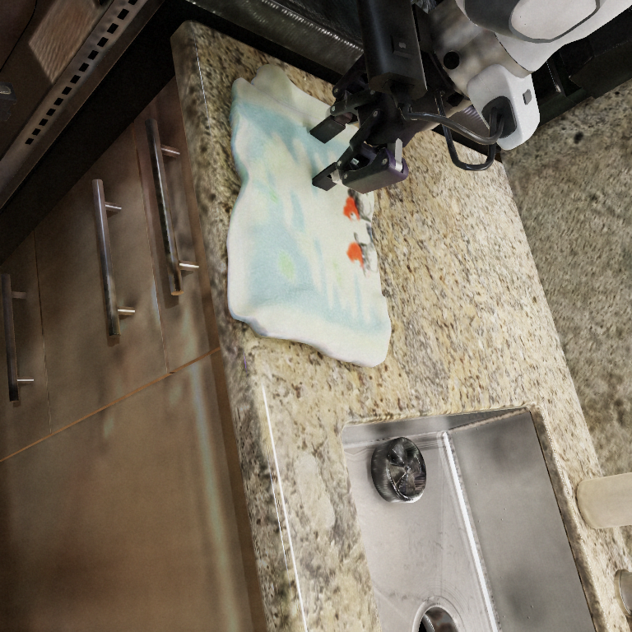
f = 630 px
Q1. What's the distance between the cupboard drawer located at x=80, y=250 and the sink drain stopper located at x=393, y=454? A rough figure will do. Reply in plain English.
A1. 19 in or so.

Q2. depth from camera for the sink drain stopper located at x=393, y=454
A rough figure will do. Reply in plain English.
A2. The depth is 31 in.

Q3. Let me know whether the spot at x=434, y=259 is farther from the camera than 40 in.
A3. no

Q4. How far off is the cupboard drawer located at x=80, y=250 from whoever took this picture? A rough figure will do. Reply in plain English.
A4. Depth: 31 in.

